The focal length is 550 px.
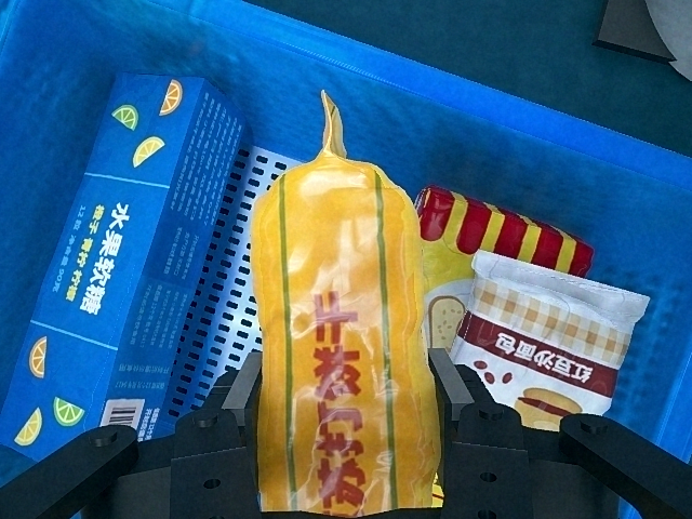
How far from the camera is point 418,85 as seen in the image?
235mm

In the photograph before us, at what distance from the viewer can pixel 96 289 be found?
0.268m

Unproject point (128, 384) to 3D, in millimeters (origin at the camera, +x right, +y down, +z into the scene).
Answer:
(-104, 60, 264)

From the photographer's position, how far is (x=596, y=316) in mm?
254

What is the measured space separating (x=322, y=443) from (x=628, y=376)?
7.80 inches

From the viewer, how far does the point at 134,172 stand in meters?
0.276

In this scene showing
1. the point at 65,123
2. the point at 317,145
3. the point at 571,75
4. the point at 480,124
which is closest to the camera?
the point at 480,124

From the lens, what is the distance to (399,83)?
0.772 ft

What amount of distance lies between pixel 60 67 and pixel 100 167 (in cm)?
5.0

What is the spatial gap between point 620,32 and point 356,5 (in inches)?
6.26

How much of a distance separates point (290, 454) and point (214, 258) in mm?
233

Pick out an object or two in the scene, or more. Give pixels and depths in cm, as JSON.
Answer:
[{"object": "yellow snack pack", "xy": [375, 436], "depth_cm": 12.0}, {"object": "blue box", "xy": [131, 214], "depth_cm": 27.0}]

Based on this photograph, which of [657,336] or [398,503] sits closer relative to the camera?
[398,503]

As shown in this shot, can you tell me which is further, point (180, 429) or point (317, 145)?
point (317, 145)

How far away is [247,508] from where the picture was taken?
3.01 inches

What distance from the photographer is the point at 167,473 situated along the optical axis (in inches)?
4.13

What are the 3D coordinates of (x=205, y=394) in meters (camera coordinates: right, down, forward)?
(-0.086, 0.083, 0.339)

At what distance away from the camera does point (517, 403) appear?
252mm
